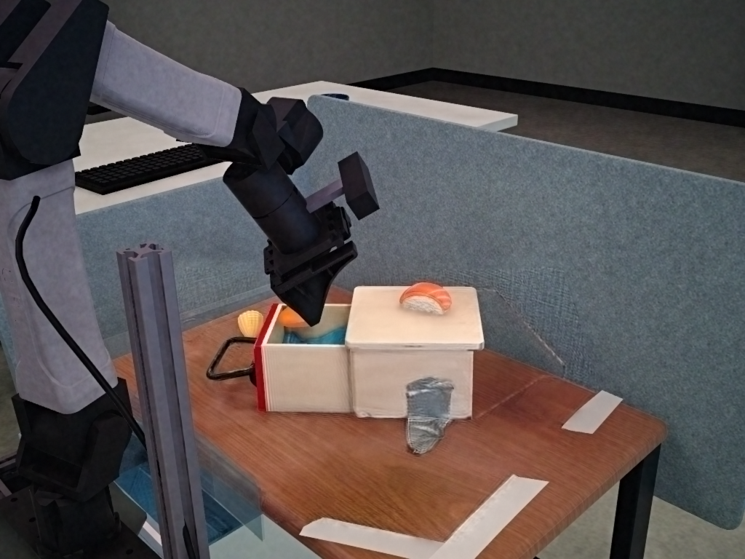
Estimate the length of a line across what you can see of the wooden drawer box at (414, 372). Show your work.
Real span ≈ 16.2 cm
Endpoints: (413, 452), (415, 310)
Span in the image = √((415 − 413)² + (452 − 310)²) = 142 px
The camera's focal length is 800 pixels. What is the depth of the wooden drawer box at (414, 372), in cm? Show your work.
Distance from the camera = focal length × real span ÷ span in the image = 800 × 16.2 ÷ 142 = 91.3 cm
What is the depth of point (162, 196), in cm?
119.1
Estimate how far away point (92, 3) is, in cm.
55.8
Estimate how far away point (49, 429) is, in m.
0.649
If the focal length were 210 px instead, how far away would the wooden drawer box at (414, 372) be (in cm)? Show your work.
Distance from the camera = focal length × real span ÷ span in the image = 210 × 16.2 ÷ 142 = 24.0 cm
